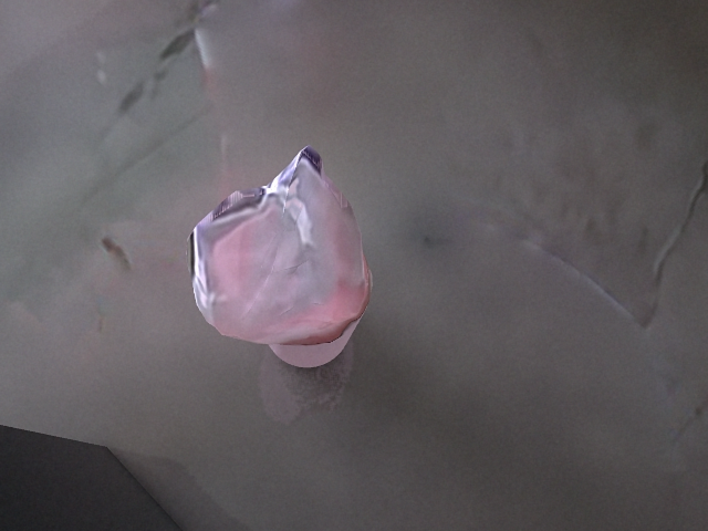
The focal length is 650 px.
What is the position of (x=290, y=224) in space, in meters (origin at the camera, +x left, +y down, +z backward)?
(0.051, -0.033, -0.513)

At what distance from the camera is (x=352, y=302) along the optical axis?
19.45 inches

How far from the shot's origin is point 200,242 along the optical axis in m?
0.496

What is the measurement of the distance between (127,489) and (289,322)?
331mm

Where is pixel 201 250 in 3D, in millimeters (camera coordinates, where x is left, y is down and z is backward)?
(116, -11, -494)

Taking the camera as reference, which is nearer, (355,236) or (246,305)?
(246,305)

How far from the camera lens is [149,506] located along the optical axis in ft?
2.298

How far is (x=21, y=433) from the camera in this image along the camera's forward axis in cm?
53.4

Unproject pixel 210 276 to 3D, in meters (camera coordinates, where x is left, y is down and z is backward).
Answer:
(0.108, 0.008, -0.487)

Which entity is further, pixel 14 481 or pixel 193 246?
pixel 193 246

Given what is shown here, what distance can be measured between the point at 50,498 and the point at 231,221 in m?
0.240

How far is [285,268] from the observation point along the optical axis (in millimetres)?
497

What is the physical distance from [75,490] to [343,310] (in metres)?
0.269

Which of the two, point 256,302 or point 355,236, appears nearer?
point 256,302

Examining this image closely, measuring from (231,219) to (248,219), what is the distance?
13mm

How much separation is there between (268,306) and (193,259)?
0.237ft

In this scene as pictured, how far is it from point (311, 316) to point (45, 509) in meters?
0.225

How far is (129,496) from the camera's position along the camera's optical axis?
0.664 metres

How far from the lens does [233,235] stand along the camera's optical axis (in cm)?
50.2

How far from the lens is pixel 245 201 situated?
1.668ft

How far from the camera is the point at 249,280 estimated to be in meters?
0.491
